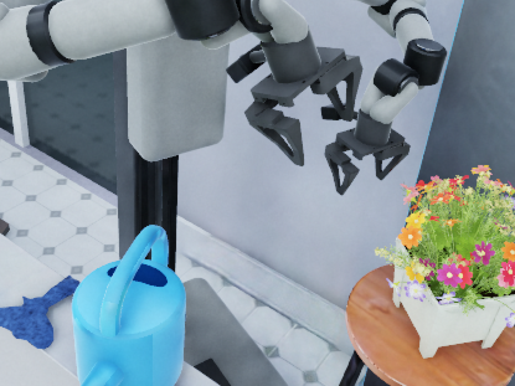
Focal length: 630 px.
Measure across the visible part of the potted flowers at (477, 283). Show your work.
True size ≈ 28.7 cm
Opposite edges: (453, 178), (492, 345)
Size in the image = √((492 - 453)² + (345 - 178)²) = 171 px
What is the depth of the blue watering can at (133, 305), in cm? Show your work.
True size ≈ 13.0 cm
Opposite edges: (71, 305), (185, 305)
Size in the image = 185 - 71 = 114 px
Distance from the camera = focal length × true size / size in the image = 630 × 13.0 / 114 = 71.8 cm
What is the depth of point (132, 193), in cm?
133.4
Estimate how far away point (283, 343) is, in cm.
189.8
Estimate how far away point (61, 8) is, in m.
0.62
